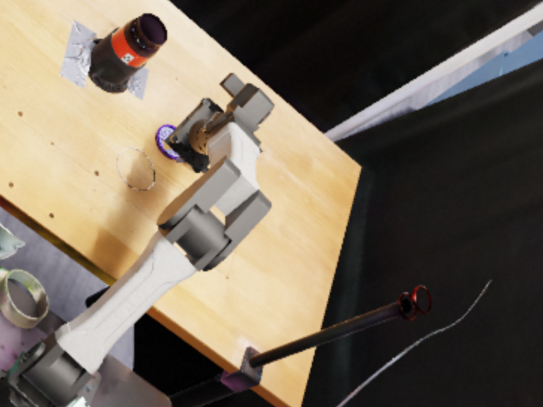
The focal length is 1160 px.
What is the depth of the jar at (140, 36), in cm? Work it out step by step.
True size ≈ 9.3 cm
Edges: (120, 58), (159, 18)
Size in pixels = √((159 - 120)² + (58 - 18)²) = 56 px
Distance from the camera = focal length · true size / size in pixels = 1160 · 9.3 / 56 = 192.6 cm
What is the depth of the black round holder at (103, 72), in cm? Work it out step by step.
True size ≈ 9.6 cm
Edges: (94, 39), (128, 82)
Size in pixels = √((128 - 94)² + (82 - 39)²) = 55 px
Distance from the camera = focal length · true size / size in pixels = 1160 · 9.6 / 55 = 202.5 cm
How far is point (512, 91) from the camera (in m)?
2.269
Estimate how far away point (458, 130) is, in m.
2.291
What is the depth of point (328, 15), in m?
2.430
